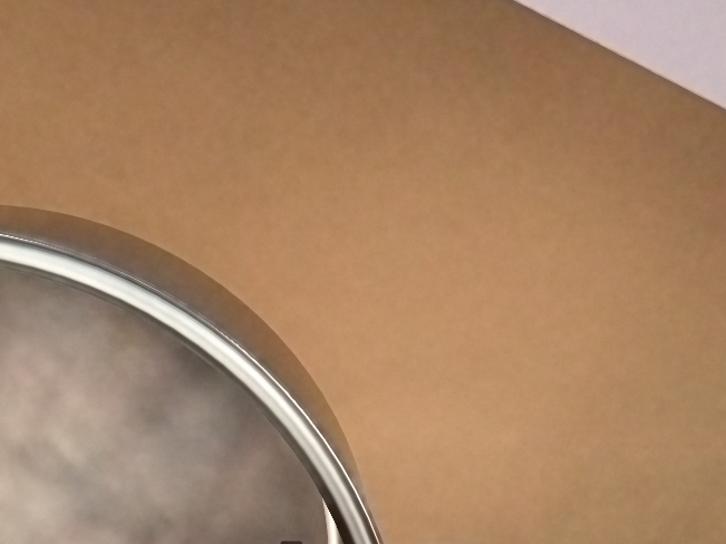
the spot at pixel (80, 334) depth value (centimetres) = 18.6
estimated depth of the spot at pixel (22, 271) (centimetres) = 15.5
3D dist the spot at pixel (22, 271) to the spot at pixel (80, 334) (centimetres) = 3.2
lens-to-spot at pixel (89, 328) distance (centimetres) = 18.6
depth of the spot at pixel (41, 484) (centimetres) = 19.2
